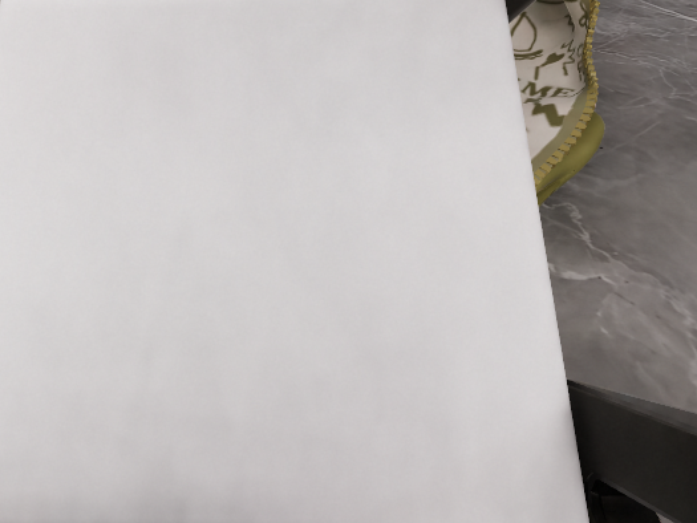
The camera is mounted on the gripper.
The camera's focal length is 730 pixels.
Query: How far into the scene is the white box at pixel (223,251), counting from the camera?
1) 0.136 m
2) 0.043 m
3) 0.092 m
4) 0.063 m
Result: 3
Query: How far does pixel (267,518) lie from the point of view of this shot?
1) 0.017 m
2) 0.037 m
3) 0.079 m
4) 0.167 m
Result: 3
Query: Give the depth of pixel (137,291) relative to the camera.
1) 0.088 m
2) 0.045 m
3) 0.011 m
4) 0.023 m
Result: 1
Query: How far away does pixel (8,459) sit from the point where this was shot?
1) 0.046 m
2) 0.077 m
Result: 2
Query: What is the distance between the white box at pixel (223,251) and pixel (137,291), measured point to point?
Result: 0.012 m.
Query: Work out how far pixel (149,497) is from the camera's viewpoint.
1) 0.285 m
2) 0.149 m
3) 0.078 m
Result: 3
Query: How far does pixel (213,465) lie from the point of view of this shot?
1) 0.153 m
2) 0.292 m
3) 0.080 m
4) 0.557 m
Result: 3
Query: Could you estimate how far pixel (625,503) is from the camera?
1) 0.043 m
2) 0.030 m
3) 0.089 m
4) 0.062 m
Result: 3
